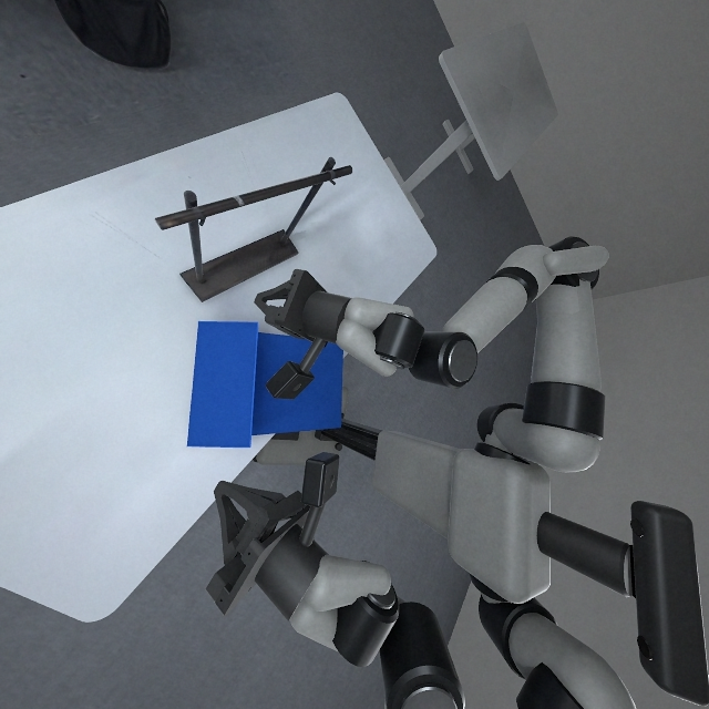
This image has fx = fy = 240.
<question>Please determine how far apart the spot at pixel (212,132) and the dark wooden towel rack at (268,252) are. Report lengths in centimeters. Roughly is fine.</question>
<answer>The straight-line distance between the spot at pixel (212,132) and the dark wooden towel rack at (268,252) is 132 centimetres.</answer>
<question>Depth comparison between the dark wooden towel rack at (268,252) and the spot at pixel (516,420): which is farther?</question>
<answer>Of the dark wooden towel rack at (268,252) and the spot at pixel (516,420), the one sitting further away is the dark wooden towel rack at (268,252).</answer>
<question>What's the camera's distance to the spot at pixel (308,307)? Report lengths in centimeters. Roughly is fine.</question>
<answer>The camera is separated from the spot at pixel (308,307) by 27 centimetres.</answer>
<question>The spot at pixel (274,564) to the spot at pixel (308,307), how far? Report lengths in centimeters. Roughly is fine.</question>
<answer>Between the spot at pixel (274,564) and the spot at pixel (308,307), the distance is 25 centimetres.</answer>
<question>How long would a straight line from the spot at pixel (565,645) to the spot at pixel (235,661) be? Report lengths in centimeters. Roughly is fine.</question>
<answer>Measured point to point, the spot at pixel (565,645) and the spot at pixel (235,661) are 180 centimetres apart.</answer>
